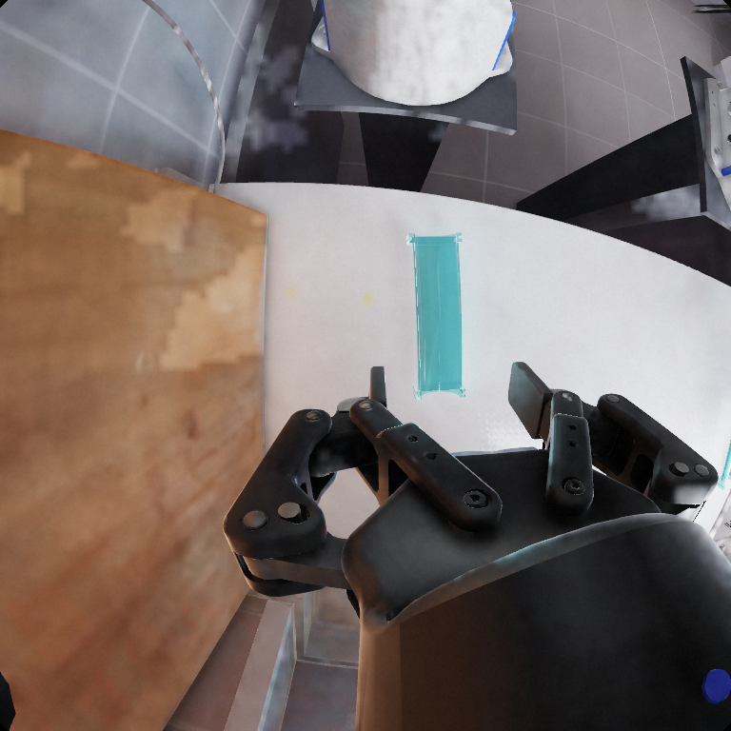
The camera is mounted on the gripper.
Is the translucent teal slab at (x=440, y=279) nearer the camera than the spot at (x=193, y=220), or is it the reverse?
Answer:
the spot at (x=193, y=220)
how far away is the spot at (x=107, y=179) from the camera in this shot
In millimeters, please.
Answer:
roughly 112 mm
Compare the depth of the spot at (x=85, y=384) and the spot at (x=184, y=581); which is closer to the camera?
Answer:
the spot at (x=85, y=384)
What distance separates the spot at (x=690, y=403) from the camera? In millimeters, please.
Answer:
roughly 305 mm
